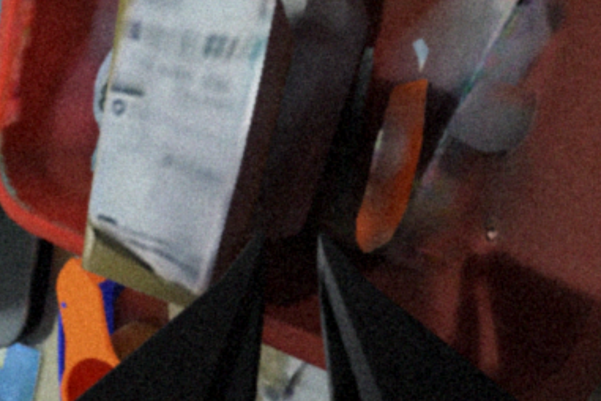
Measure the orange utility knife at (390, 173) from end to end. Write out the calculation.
Physical size: about 12.8 cm
Endpoints: (372, 250), (414, 80)
Apparent size = sqrt((414 - 372)^2 + (250 - 80)^2) = 175 px
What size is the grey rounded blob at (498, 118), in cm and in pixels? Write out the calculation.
Physical size: about 4.2 cm
Endpoints: (460, 105), (528, 129)
Apparent size = sqrt((528 - 460)^2 + (129 - 105)^2) = 72 px
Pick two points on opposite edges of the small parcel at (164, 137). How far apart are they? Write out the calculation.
Physical size: about 7.9 cm
Endpoints: (101, 128), (268, 153)
Apparent size = sqrt((268 - 101)^2 + (153 - 128)^2) = 169 px
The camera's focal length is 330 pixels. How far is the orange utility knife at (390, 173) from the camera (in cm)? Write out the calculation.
Depth = focal length * physical size / apparent size = 330 * 12.8 / 175 = 24.1 cm
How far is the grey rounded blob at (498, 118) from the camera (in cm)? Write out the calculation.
Depth = focal length * physical size / apparent size = 330 * 4.2 / 72 = 19.2 cm
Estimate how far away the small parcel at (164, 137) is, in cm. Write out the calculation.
Depth = focal length * physical size / apparent size = 330 * 7.9 / 169 = 15.4 cm
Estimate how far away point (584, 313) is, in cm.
14.4
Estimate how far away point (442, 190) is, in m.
0.240
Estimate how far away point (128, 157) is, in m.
0.153
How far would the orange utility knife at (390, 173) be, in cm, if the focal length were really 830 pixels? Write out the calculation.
Depth = focal length * physical size / apparent size = 830 * 12.8 / 175 = 60.7 cm
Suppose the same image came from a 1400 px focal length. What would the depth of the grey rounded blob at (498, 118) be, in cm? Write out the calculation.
Depth = focal length * physical size / apparent size = 1400 * 4.2 / 72 = 81.7 cm
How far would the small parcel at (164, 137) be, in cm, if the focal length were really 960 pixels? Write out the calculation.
Depth = focal length * physical size / apparent size = 960 * 7.9 / 169 = 44.9 cm
